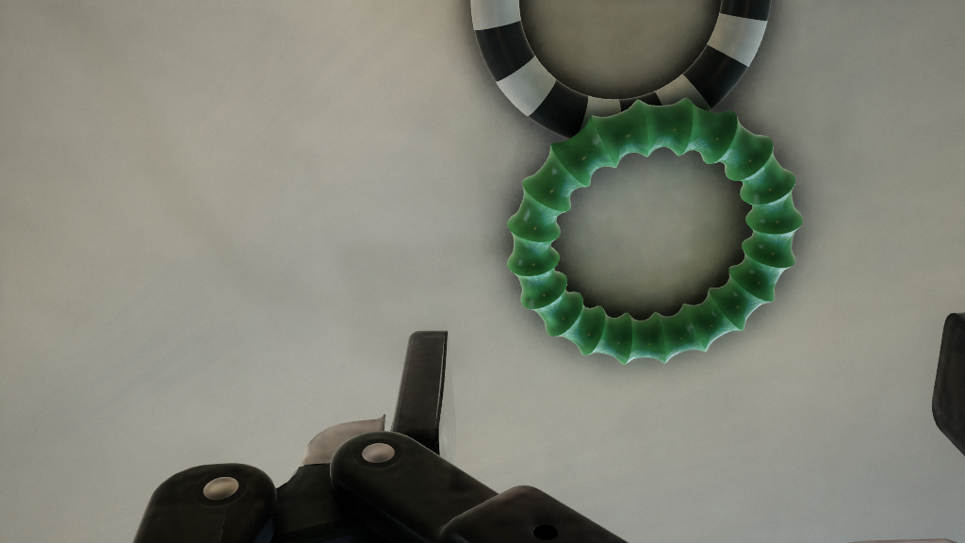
the green ring located at (780, 217) offset from the jaw tips along pointing direction:
1.0 in.
gripper-frame offset to point (890, 263):
Right by 2.3 in, up by 0.0 in and forward by 1.6 in.
point (633, 242) fingertip range:
1.6 in.
fingertip-to-point (828, 30) distance:
3.0 in.
shift to point the jaws at the green ring located at (780, 217):
Right by 1.0 in and up by 0.6 in.
